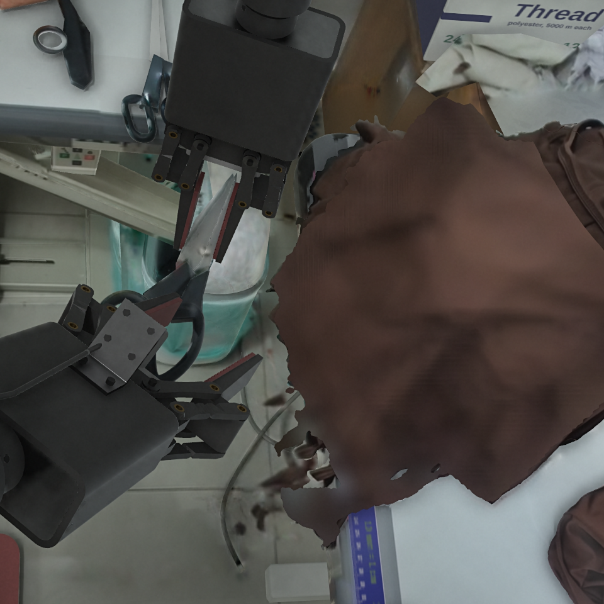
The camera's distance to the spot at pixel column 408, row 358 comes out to 84.8 cm.
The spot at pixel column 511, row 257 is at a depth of 84.0 cm.
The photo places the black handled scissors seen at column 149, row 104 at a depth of 98.7 cm.
